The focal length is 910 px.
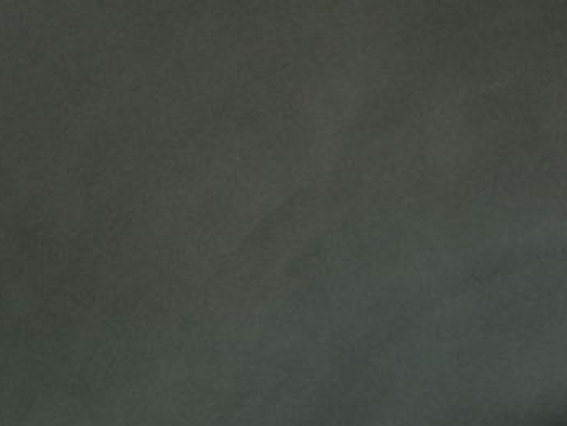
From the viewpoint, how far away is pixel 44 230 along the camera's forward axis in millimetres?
147

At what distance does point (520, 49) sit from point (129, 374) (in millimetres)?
87

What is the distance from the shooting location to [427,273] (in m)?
0.169

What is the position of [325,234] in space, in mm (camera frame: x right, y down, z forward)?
(8, 4, 167)

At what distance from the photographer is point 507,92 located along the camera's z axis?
0.522 feet

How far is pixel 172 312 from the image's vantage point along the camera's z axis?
0.163m

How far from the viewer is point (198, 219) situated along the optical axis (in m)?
0.160

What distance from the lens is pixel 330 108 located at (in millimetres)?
158

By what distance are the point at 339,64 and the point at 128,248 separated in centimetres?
4.6

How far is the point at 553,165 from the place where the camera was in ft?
0.536

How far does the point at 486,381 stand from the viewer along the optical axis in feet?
0.537

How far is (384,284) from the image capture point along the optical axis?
17.0 centimetres

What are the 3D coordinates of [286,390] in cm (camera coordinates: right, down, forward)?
(0.1, 3.3, 17.0)

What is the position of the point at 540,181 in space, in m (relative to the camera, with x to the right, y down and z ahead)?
(0.047, -0.006, 0.164)
